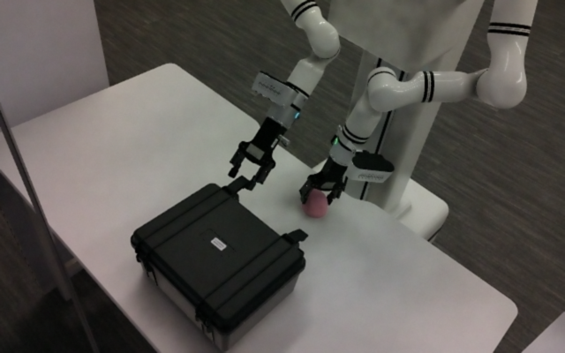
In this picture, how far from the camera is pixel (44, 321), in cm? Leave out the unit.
165.6
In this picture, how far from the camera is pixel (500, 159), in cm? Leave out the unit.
250.7
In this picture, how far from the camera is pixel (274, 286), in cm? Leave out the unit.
85.9
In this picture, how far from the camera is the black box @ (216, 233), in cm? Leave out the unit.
91.5
